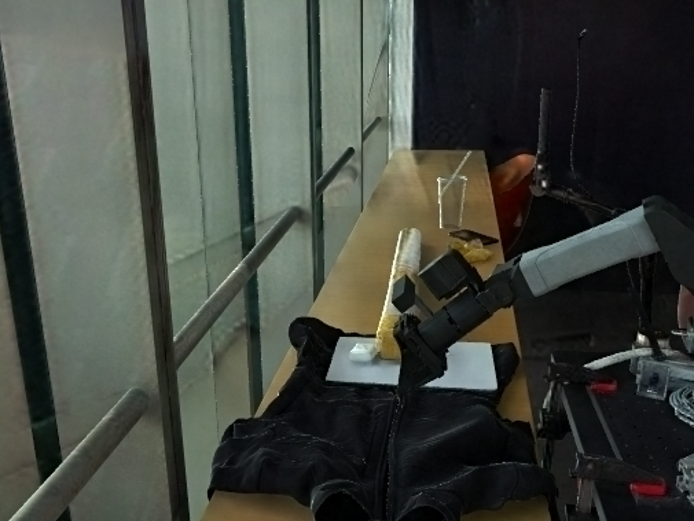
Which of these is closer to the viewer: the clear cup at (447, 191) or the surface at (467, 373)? The surface at (467, 373).
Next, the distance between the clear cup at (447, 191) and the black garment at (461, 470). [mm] 1350 mm.
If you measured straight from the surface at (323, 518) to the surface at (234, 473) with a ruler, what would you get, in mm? 159 mm.
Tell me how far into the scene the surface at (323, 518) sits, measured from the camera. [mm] 937 mm.
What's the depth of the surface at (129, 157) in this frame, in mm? 827 mm.
